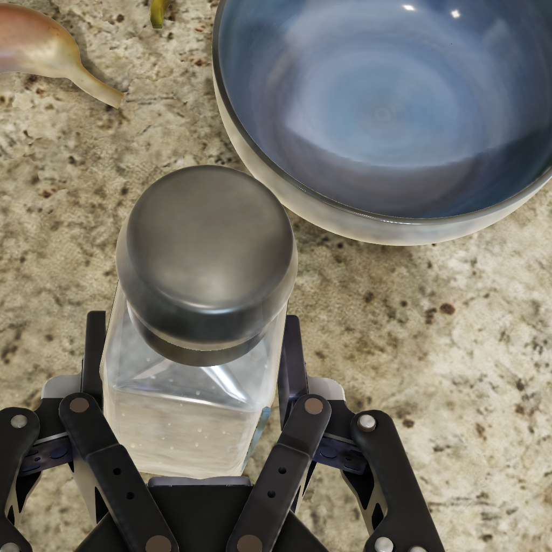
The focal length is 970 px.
<question>camera to point (484,361) distance pls
Use cm. A rough figure will do. Answer in a sentence.</question>
<answer>The depth of point (484,361) is 48 cm.</answer>
<question>When you look at this photo, can you tell me which of the two, point (283,214) or point (411,399), is positioned farther away from the camera that took it? Answer in a sentence.</question>
<answer>Of point (283,214) and point (411,399), the one farther from the camera is point (411,399).</answer>
<question>Say the depth of point (481,526). Use cm. A rough figure will do. Answer in a sentence.</question>
<answer>The distance from the camera to point (481,526) is 45 cm.</answer>
<question>Estimate depth: point (463,329). Use cm. A rough figure will do. Answer in a sentence.</question>
<answer>Point (463,329) sits 48 cm from the camera.</answer>
<question>I want to know how far point (426,423) is from the camera. Use cm. A rough figure will do. Answer in a sentence.</question>
<answer>The distance between the lens and point (426,423) is 46 cm.</answer>
<question>How far do you reckon point (463,329) is from point (426,423), in cm? A rough figure will do. Answer in a sentence.</question>
<answer>The distance from point (463,329) to point (426,423) is 5 cm.</answer>
